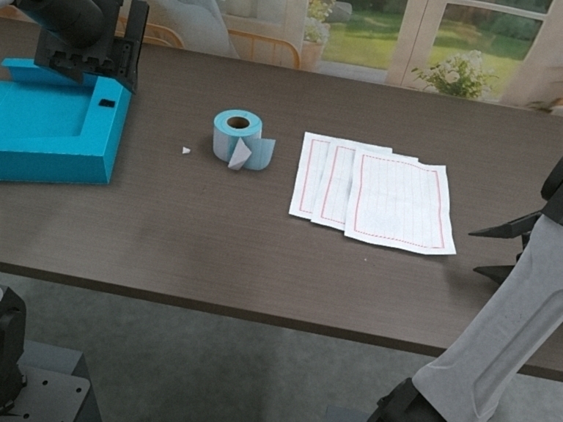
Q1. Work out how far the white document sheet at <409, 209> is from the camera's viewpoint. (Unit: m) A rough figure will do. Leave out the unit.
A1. 0.87

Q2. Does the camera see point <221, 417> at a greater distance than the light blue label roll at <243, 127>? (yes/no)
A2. Yes.

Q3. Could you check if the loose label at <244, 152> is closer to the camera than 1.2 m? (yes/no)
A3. Yes.

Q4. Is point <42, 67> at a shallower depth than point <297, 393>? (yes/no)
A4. Yes.

